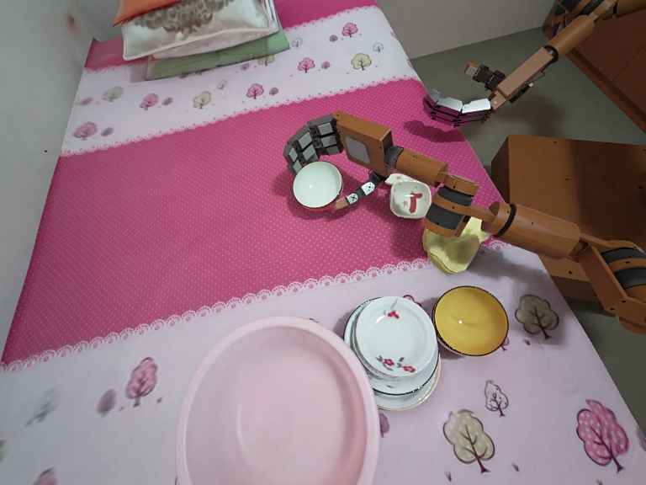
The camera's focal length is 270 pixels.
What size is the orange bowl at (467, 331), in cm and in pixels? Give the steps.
Actual size: about 13.0 cm
Opposite edges: (447, 345), (495, 296)
Size in pixels = sqrt((495 - 447)^2 + (345 - 296)^2) = 69 px
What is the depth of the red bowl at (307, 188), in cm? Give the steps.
Actual size: about 13.2 cm
Opposite edges: (292, 185), (342, 185)
Size in pixels = 342 - 292 = 50 px
Depth = focal length * actual size / size in pixels = 270 * 13.2 / 50 = 71.3 cm
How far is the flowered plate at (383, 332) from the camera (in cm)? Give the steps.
Actual size: about 13.7 cm
Opposite edges: (369, 363), (423, 309)
Size in pixels = sqrt((423 - 369)^2 + (363 - 309)^2) = 76 px
Depth = focal length * actual size / size in pixels = 270 * 13.7 / 76 = 48.7 cm
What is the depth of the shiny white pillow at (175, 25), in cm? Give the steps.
Actual size: about 50.1 cm
Opposite edges: (122, 36), (264, 7)
Size in pixels = sqrt((264 - 122)^2 + (36 - 7)^2) = 145 px
Depth = focal length * actual size / size in pixels = 270 * 50.1 / 145 = 93.3 cm
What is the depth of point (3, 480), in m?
0.566
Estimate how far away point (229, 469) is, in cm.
50.0
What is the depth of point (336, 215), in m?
0.758
